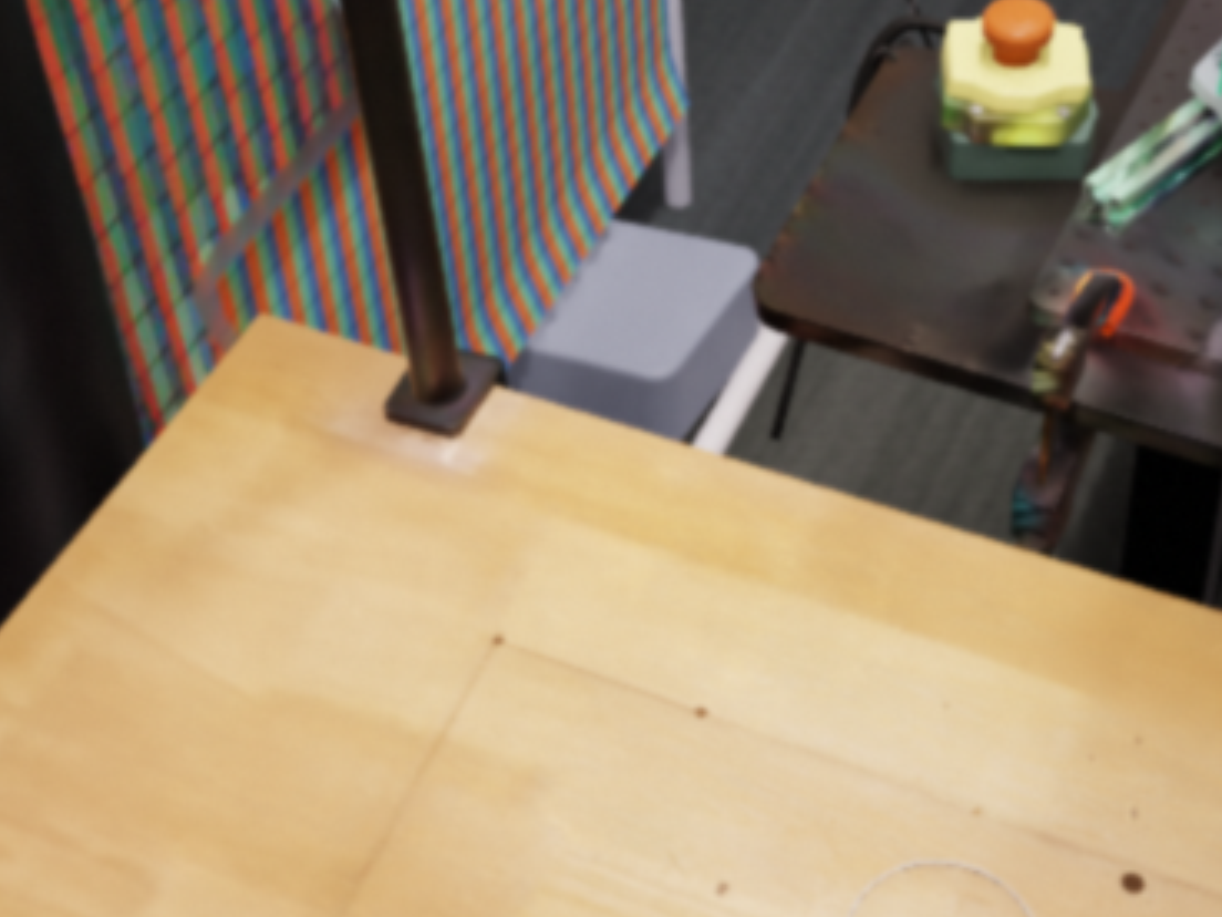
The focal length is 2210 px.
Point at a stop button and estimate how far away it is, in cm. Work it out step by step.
Pixel: (1034, 127)
Edges: (933, 88), (1091, 88)
Apparent size = 1091 - 933 = 158 px
Actual size ~ 9.1 cm
Distance from the camera = focal length * actual size / apparent size = 2210 * 9.1 / 158 = 127.3 cm
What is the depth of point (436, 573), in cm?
104.9
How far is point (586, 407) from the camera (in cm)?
221.0
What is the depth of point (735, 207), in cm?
253.0
